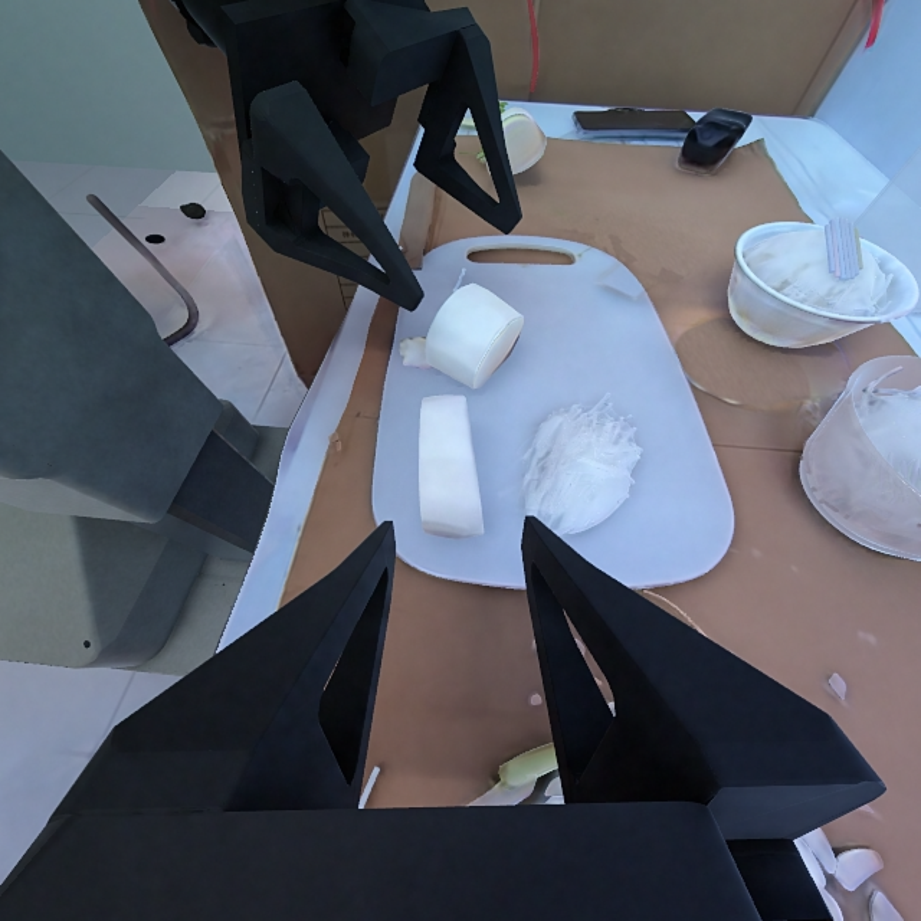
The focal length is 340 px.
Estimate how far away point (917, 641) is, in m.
0.17
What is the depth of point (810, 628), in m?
0.17
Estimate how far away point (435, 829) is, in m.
0.03
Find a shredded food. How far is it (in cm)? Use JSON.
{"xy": [810, 281], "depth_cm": 23.3}
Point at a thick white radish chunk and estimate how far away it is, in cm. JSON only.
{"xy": [442, 485], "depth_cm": 14.8}
